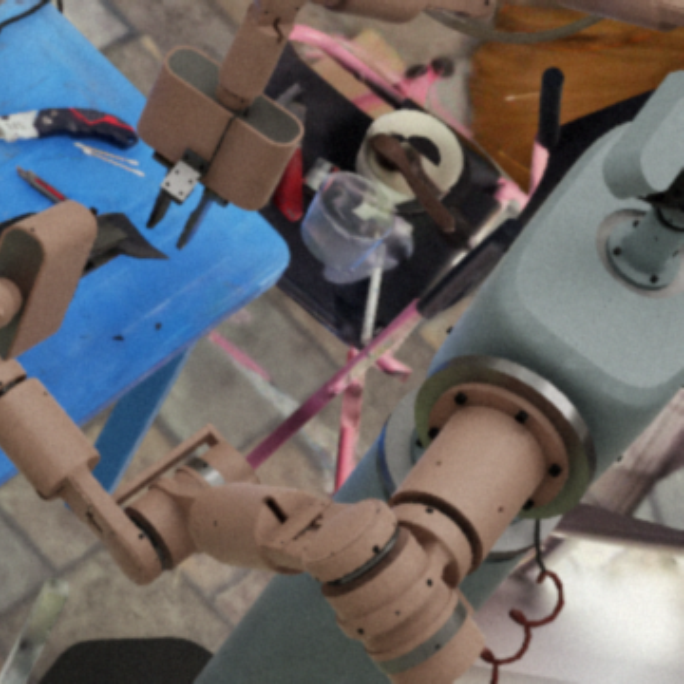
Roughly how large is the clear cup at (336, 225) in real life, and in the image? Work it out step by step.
True span ≈ 10.3 cm
Endpoints: (310, 252), (376, 186)
Span in the image = √((376 − 310)² + (252 − 186)²) = 93 px
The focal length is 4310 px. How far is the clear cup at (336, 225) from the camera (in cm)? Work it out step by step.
Distance = focal length × true span ÷ span in the image = 4310 × 10.3 ÷ 93 = 477.3 cm
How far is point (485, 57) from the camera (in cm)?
543.0
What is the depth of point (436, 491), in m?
3.58
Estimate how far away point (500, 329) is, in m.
3.65
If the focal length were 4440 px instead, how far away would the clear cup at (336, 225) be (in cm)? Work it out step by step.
Distance = focal length × true span ÷ span in the image = 4440 × 10.3 ÷ 93 = 491.7 cm
